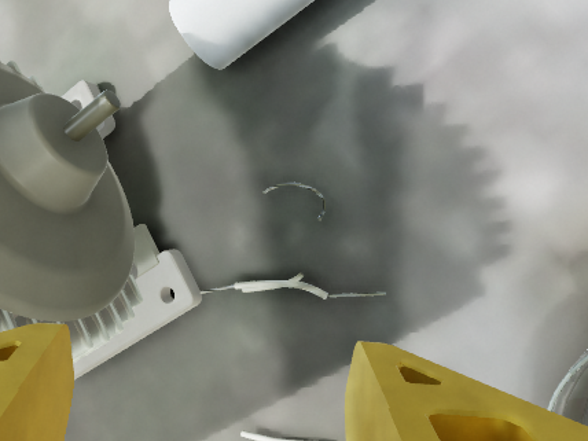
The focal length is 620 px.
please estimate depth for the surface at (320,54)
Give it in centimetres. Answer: approximately 30.8 centimetres
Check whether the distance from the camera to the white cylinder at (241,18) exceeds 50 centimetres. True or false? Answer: false
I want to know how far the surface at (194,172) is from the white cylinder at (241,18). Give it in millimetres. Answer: approximately 91 millimetres
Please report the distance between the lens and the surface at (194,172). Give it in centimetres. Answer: approximately 33.7 centimetres
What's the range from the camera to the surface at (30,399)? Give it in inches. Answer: approximately 2.9 inches
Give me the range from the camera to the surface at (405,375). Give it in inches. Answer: approximately 3.4 inches
